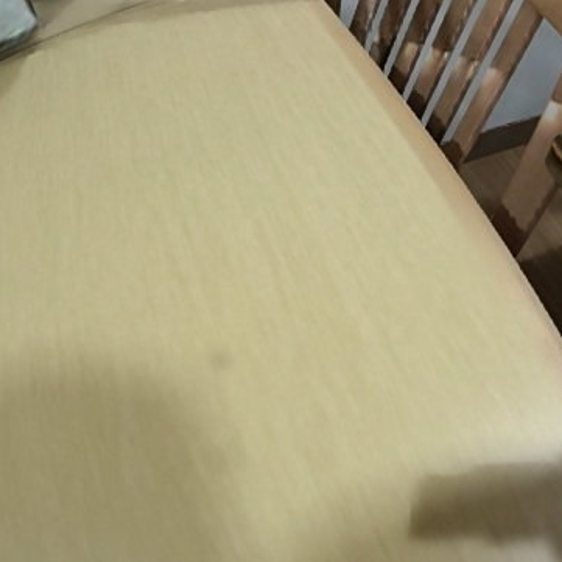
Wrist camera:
Prompt: Camera distance of the surface at (276, 162)?
Response: 34.8 cm.

Prompt: Taking depth into account, what's the distance between the surface at (251, 72) and the surface at (382, 455)?
Response: 31.6 cm.

Prompt: Given the surface at (10, 512) and the surface at (251, 72), return the one closer to the camera.
Response: The surface at (10, 512).

Prompt: What's the extra depth of the surface at (105, 77) beyond the surface at (528, 522)?
Response: 21.0 cm.

Prompt: Based on this photo, what's the distance between the surface at (259, 410) and the surface at (105, 77)?
Response: 33.8 cm.

Prompt: Estimate how far the surface at (10, 512) lies from the surface at (276, 162) in the physical scene.
Response: 28.2 cm.

